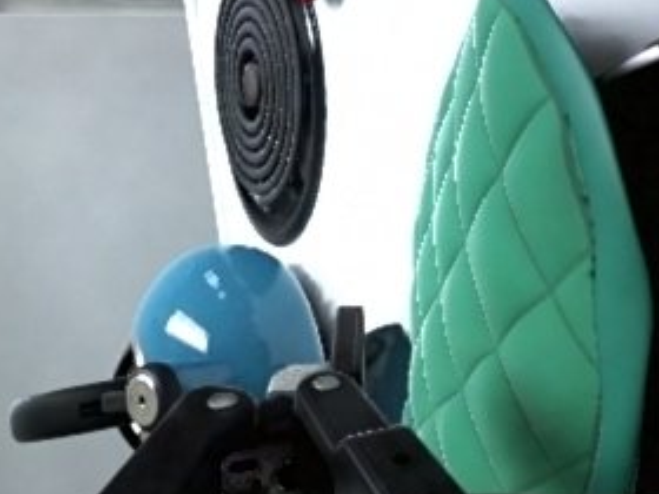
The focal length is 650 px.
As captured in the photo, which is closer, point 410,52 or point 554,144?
point 554,144

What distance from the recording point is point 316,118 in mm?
422

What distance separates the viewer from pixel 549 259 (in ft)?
0.471

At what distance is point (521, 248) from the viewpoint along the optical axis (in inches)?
6.06

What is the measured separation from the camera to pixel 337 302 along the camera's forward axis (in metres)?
0.442

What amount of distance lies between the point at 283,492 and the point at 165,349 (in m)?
0.316

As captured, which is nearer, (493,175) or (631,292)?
(631,292)

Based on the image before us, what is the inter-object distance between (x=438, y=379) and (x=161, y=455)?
0.137 m

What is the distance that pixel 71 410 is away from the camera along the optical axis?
15.23 inches

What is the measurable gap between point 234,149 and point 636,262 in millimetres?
475

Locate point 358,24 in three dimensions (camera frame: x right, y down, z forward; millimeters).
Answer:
(17, -127, 360)

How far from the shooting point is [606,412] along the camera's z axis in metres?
0.135

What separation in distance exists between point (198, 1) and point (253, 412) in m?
0.625

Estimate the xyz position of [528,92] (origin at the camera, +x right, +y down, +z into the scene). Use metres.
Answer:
(0.046, -0.036, 0.146)

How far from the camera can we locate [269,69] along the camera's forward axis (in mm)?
471

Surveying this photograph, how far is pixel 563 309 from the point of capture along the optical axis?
0.466 feet

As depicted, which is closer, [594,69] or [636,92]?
[636,92]
